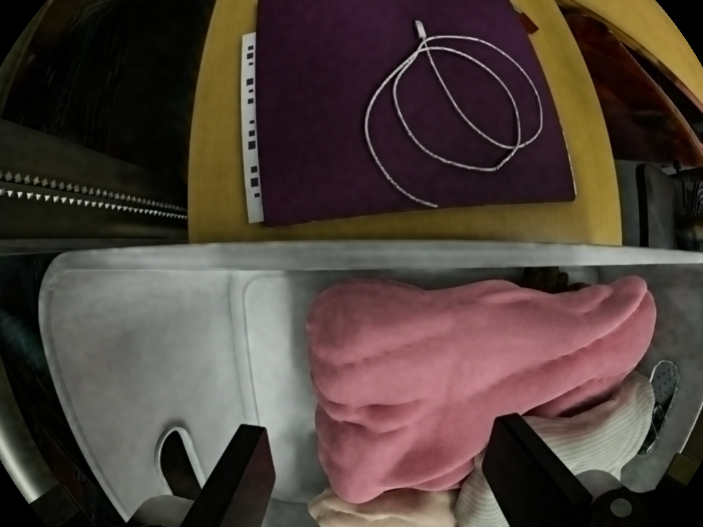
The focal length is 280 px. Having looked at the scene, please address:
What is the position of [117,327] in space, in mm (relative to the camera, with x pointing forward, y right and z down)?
(84, -97, 27)

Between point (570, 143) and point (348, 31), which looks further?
point (570, 143)

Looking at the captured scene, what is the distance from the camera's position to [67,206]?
106 mm

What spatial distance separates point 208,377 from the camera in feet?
0.520

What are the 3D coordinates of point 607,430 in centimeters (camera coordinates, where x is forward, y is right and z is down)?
(9.7, 15.9, 10.4)

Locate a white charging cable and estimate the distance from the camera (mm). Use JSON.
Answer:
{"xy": [421, 36], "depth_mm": 186}

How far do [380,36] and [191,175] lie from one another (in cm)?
20.7

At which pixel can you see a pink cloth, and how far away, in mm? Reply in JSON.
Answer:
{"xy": [442, 359], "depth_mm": 119}

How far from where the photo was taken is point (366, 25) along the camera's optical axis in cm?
18.7

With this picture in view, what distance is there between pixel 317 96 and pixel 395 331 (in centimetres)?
18.4

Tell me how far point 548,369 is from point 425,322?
80mm

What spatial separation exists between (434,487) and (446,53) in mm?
337

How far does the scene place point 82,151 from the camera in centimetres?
11.3

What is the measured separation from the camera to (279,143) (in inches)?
7.63

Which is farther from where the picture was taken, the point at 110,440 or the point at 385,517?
the point at 385,517

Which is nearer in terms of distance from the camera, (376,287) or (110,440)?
(110,440)

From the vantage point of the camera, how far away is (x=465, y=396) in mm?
129

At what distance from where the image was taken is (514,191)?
0.201m

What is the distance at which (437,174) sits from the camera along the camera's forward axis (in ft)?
0.652
